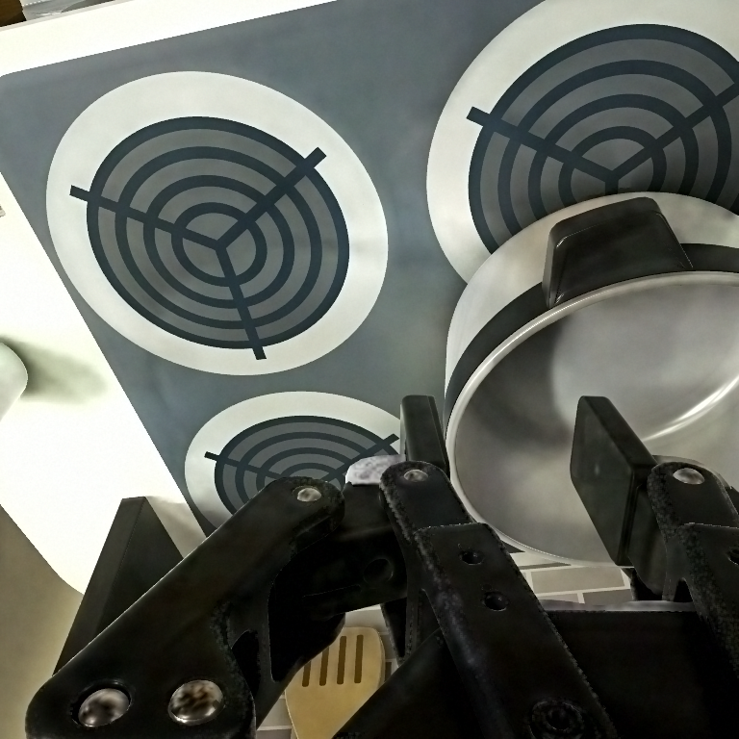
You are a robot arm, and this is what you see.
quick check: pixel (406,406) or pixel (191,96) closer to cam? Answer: Pixel (406,406).
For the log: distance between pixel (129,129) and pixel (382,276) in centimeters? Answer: 9.5 centimetres.
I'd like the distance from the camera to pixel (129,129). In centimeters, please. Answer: 22.3 centimetres.
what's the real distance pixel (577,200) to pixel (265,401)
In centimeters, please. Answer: 14.5 centimetres.
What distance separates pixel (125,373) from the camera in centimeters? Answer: 28.8 centimetres.
